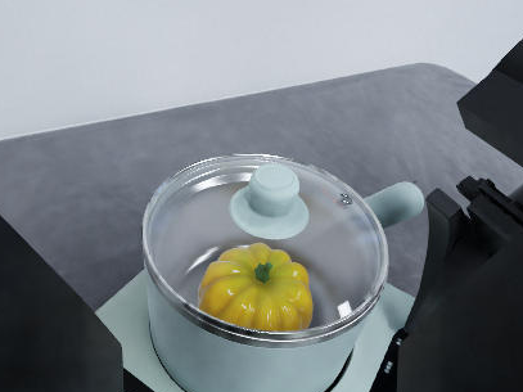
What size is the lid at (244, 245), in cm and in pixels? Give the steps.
Actual span ≈ 15.2 cm
Opposite edges: (142, 245), (386, 245)
Apparent span = 386 − 142 = 244 px
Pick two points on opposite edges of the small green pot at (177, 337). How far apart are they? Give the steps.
Actual span ≈ 12.8 cm
Opposite edges: (151, 333), (354, 343)
Apparent span = √((354 − 151)² + (343 − 333)²) = 203 px
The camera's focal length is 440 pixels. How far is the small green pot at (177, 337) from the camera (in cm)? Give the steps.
Depth = focal length × actual span ÷ apparent span = 440 × 12.8 ÷ 203 = 27.7 cm
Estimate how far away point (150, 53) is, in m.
0.60
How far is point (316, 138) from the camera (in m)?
0.65
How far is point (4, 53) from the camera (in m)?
0.51
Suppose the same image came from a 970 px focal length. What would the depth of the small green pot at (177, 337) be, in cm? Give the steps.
Depth = focal length × actual span ÷ apparent span = 970 × 12.8 ÷ 203 = 61.2 cm
